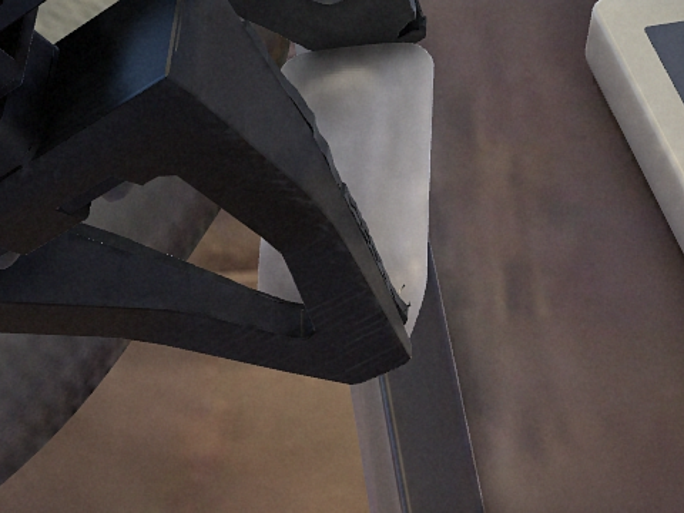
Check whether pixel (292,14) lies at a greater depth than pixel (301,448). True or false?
false
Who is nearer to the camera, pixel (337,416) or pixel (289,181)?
pixel (289,181)
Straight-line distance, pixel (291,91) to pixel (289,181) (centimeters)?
1.3
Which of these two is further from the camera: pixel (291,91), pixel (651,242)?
pixel (651,242)
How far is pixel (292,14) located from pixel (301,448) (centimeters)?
89.7
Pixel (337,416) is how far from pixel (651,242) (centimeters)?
76.0
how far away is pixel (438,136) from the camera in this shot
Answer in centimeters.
52.5
